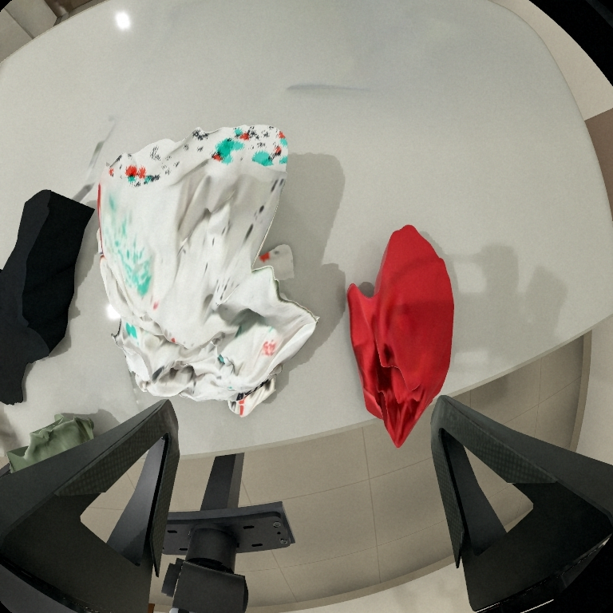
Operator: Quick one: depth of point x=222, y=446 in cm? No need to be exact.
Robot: 37 cm
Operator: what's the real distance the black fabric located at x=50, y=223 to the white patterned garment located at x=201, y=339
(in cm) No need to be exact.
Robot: 24 cm
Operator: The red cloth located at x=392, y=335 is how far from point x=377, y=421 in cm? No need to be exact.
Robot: 15 cm
